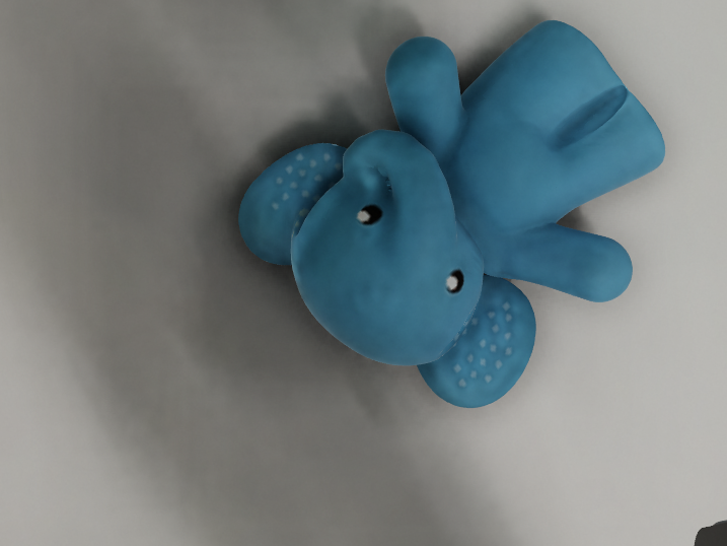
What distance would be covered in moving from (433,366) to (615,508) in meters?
0.063

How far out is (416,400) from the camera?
0.852 feet

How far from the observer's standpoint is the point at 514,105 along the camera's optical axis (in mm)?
229

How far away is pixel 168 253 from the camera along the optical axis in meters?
0.256

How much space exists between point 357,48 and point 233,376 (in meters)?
0.088

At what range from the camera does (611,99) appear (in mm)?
230

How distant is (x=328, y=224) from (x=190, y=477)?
3.14 inches

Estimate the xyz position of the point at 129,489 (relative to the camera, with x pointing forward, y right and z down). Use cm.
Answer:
(26.1, -5.9, 5.5)

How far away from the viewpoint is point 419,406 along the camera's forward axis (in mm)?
260

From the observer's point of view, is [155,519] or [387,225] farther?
[155,519]

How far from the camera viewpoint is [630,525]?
0.263 m

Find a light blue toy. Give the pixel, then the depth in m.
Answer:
(369, 228), 0.221 m

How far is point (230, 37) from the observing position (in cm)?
25.1

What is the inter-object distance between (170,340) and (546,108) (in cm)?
10.9

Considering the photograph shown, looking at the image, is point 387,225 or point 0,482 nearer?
point 387,225

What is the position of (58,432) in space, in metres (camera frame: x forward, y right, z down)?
(0.260, -0.077, 0.040)

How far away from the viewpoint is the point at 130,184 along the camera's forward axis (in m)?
0.254
